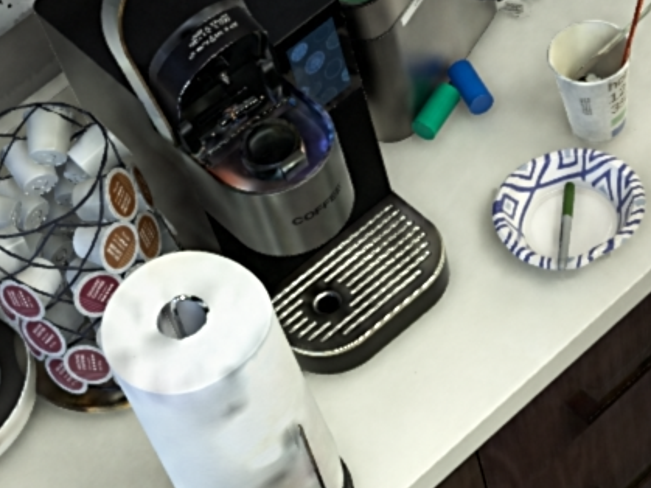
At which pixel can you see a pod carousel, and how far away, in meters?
[47, 314], 1.809 meters

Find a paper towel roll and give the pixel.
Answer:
[213,418]

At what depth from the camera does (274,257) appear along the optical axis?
186.9cm

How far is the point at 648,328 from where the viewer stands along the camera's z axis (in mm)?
1966

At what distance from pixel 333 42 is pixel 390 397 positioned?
358 mm

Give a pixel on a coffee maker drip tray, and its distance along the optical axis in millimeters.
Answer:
[407, 274], 1868 millimeters

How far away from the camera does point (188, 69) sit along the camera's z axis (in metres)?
1.608

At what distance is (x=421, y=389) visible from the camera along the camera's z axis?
1.832 m

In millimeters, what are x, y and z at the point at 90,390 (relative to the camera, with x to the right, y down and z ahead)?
(-240, 151, 1891)

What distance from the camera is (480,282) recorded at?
1896 mm

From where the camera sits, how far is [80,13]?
1768mm

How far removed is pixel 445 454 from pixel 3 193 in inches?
19.78

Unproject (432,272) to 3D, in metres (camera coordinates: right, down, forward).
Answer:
(0.109, 0.029, 1.862)

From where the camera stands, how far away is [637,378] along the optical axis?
192.5cm

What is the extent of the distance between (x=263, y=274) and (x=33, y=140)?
0.264 m

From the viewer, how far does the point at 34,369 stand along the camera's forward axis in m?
1.917
